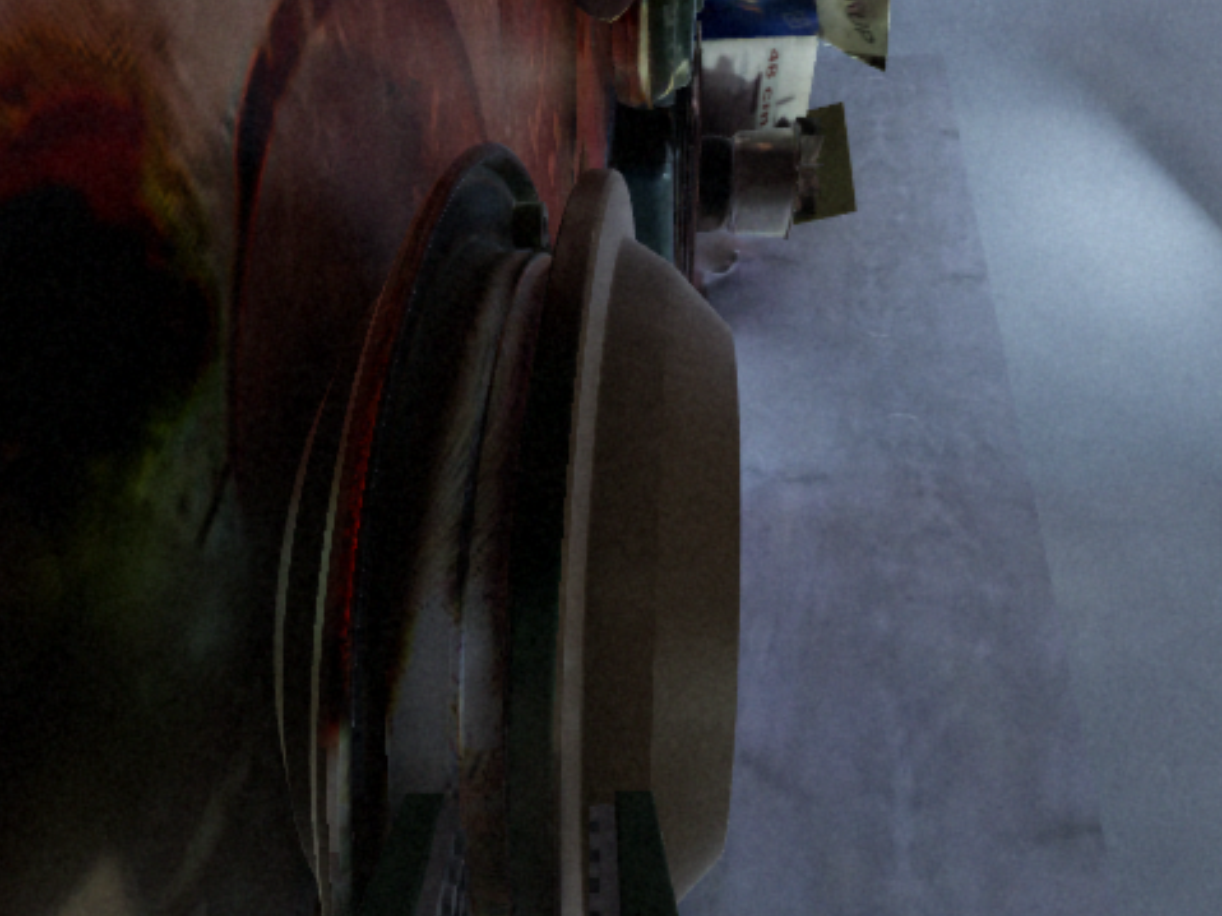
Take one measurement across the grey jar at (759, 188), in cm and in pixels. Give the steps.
Real span: about 9.3 cm
Edge pixels: (757, 234), (763, 130)
Apparent span = sqrt((763 - 757)^2 + (234 - 130)^2) = 104 px
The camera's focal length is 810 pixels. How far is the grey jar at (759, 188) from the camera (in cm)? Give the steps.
Depth = focal length * real span / apparent span = 810 * 9.3 / 104 = 72.4 cm
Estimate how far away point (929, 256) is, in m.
0.910
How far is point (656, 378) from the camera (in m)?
0.131
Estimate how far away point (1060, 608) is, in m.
0.705
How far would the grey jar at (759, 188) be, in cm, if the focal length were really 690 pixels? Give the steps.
Depth = focal length * real span / apparent span = 690 * 9.3 / 104 = 61.7 cm
